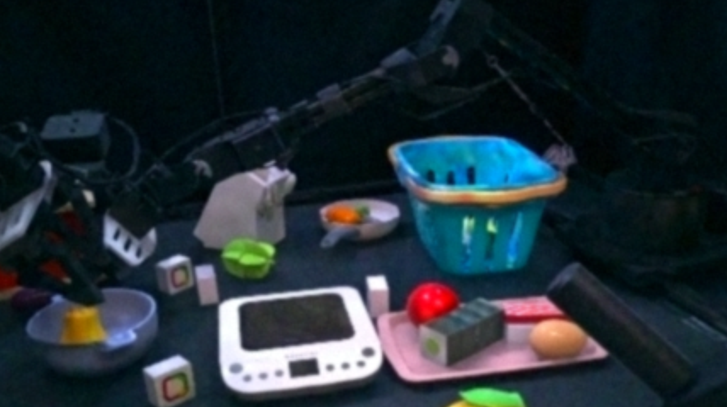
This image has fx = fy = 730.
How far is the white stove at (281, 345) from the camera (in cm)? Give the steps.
Actual size ≈ 15.4 cm
Edges: (219, 353), (377, 335)
Size in the image = sqrt((377 - 219)^2 + (353 - 335)^2) = 159 px
Depth = focal length * actual size / size in the image = 730 * 15.4 / 159 = 70.7 cm
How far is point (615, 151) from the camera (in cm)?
125.8
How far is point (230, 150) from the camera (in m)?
0.81
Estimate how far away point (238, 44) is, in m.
1.10
